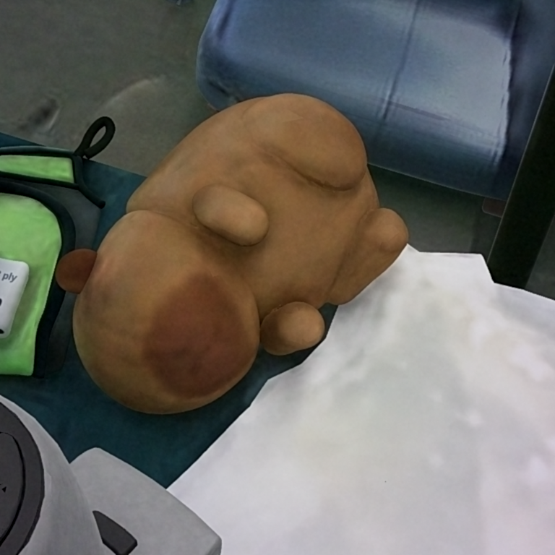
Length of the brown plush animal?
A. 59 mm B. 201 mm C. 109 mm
B. 201 mm
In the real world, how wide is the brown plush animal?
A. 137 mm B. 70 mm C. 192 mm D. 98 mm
A. 137 mm
